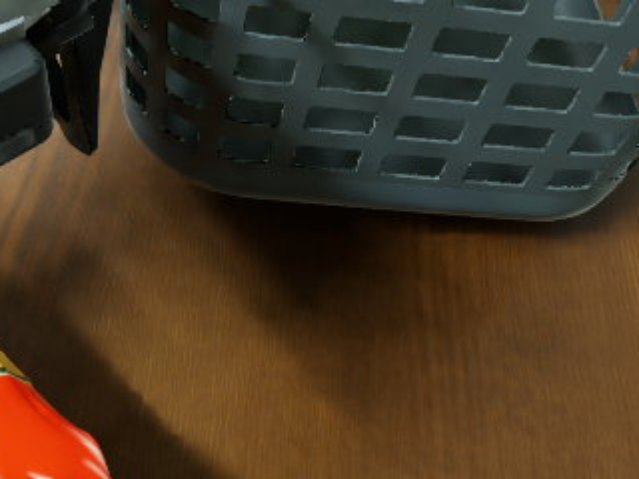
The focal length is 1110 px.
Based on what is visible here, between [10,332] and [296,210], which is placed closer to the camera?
[10,332]

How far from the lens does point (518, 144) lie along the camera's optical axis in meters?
0.504

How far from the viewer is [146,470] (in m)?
0.390

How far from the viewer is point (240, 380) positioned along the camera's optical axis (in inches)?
16.66

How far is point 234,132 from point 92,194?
0.273 feet

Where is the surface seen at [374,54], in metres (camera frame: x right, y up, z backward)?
(0.019, 0.064, -0.387)

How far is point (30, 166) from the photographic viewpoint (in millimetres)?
468

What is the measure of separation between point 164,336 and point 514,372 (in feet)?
0.462

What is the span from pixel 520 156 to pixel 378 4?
0.340ft

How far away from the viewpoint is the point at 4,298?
0.422 metres

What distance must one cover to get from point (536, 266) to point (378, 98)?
132 millimetres

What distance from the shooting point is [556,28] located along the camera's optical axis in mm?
384

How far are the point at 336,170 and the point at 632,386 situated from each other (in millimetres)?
149

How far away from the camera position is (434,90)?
516 millimetres

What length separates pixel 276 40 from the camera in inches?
14.87

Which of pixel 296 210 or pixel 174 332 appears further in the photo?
pixel 296 210

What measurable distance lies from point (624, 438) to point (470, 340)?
0.225 feet

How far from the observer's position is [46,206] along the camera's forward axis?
17.94 inches

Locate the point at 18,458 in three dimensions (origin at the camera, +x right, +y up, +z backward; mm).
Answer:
(-83, -60, -304)

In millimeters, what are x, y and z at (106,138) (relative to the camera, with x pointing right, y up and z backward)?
(-95, 45, -488)
